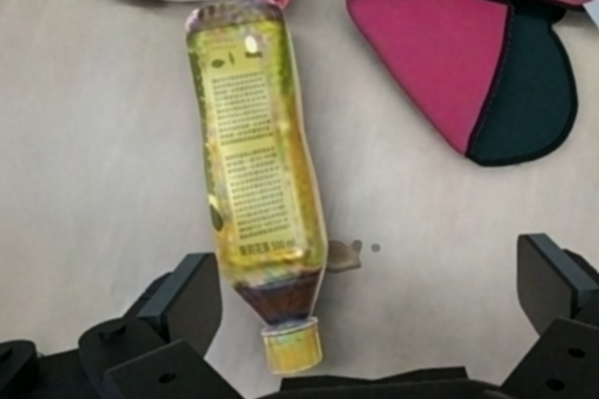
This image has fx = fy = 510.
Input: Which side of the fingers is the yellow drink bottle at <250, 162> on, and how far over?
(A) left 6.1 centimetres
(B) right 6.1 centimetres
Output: A
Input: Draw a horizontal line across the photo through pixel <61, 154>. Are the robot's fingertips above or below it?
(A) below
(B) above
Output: A
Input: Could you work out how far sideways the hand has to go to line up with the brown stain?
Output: left 0.8 centimetres
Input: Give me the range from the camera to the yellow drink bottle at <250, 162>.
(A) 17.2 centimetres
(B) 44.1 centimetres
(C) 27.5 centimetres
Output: C
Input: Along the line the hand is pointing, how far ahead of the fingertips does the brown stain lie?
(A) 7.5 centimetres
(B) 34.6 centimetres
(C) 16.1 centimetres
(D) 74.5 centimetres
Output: C
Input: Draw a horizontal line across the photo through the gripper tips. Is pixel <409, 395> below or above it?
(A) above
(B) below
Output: B
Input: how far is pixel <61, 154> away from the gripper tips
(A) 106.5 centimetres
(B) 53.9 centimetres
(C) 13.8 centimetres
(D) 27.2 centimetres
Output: D
